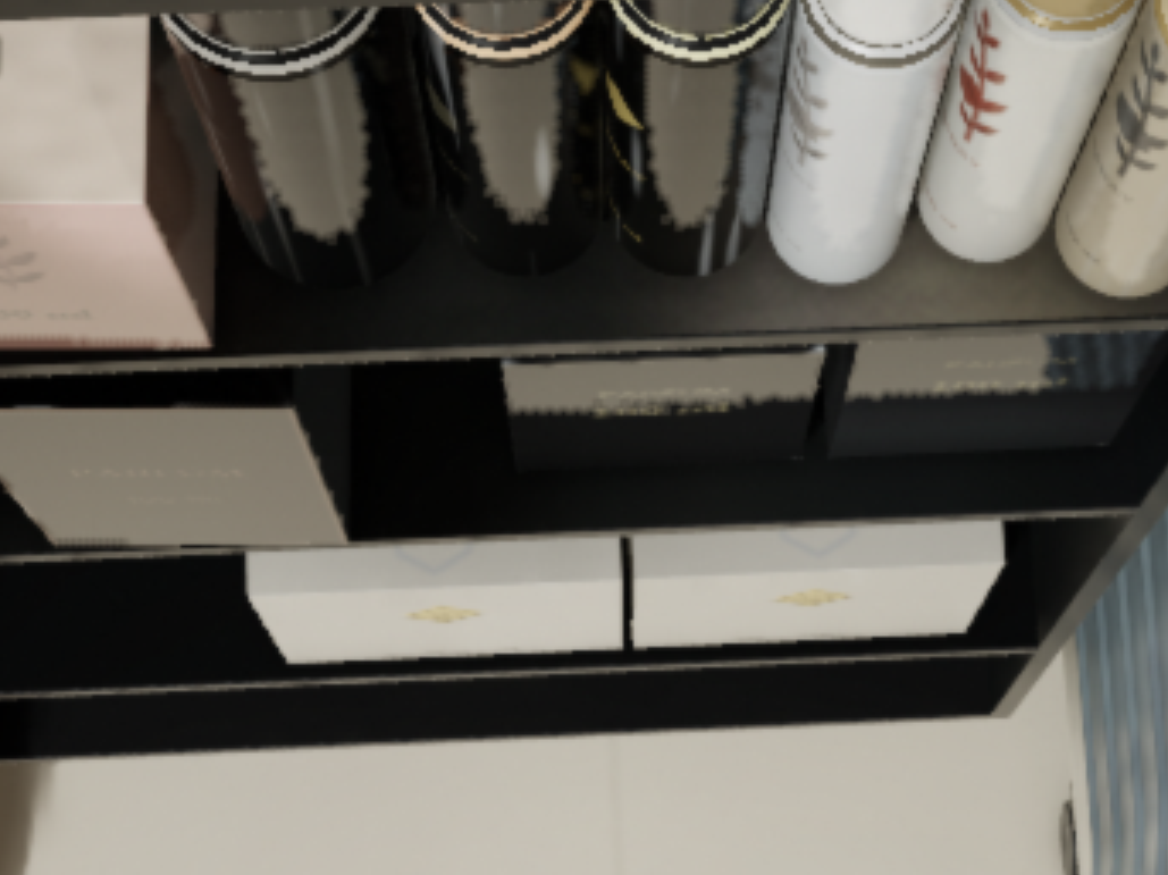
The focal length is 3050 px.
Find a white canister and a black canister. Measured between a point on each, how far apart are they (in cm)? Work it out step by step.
White canister: at (1006, 137), depth ≈ 81.9 cm
Black canister: at (699, 59), depth ≈ 74.5 cm
Gap across the image ≈ 8.2 cm
Depth gap = 81.9 - 74.5 = 7.4 cm
Distance = sqrt(gap across the image^2 + depth gap^2) = sqrt(8.2^2 + 7.4^2) = 11.0 cm
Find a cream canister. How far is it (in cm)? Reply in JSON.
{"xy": [1139, 192], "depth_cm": 83.6}
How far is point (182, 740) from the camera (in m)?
1.65
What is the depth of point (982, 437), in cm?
115.8
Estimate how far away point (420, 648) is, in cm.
143.6
